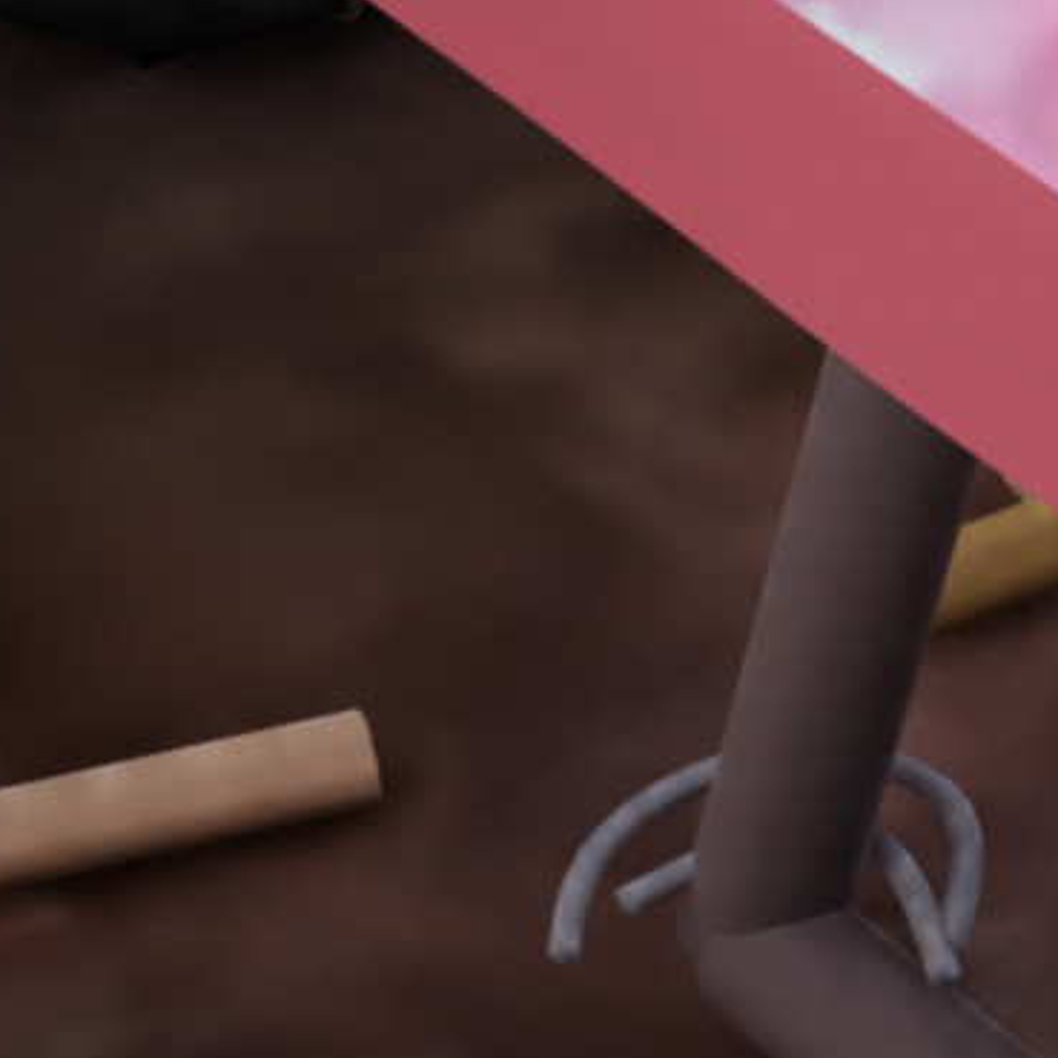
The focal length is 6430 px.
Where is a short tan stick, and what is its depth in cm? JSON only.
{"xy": [173, 818], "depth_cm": 71.8}
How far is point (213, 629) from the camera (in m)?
0.752
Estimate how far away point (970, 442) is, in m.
0.324
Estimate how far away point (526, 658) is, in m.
0.746
